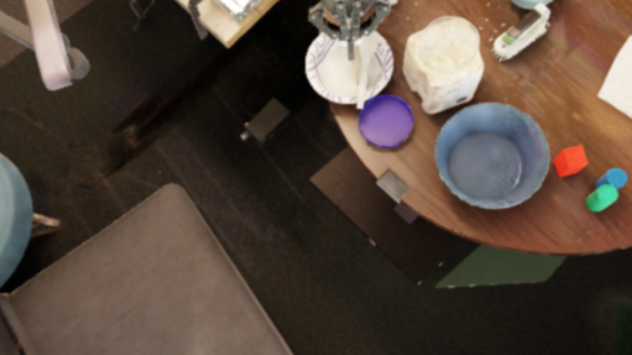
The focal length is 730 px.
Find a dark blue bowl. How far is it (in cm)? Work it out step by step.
Pixel: (513, 163)
Endpoints: (434, 155), (549, 155)
Size in the image = 549 - 434 = 115 px
Actual size ≈ 17.4 cm
Distance = focal length × actual size / size in the image = 730 × 17.4 / 115 = 110.5 cm
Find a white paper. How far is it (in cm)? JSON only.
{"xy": [631, 72], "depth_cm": 121.2}
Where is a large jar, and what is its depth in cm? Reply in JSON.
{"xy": [444, 61], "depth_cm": 114.5}
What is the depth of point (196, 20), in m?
1.647
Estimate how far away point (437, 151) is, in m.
1.173
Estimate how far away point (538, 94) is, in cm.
122.8
